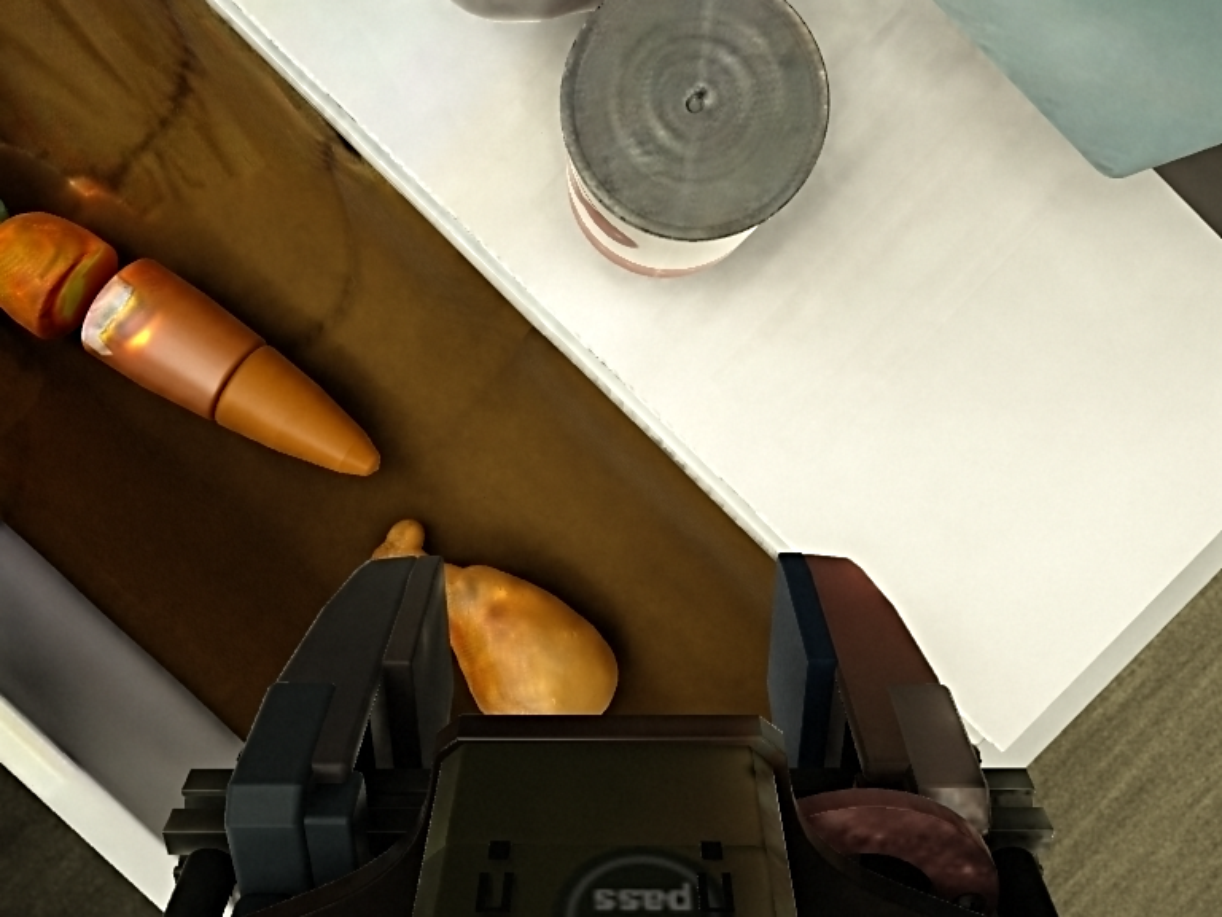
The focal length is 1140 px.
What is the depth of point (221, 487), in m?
0.37
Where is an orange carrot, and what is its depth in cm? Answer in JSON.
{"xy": [131, 328], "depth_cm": 33.4}
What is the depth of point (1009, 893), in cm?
12.3
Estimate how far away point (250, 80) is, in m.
0.32
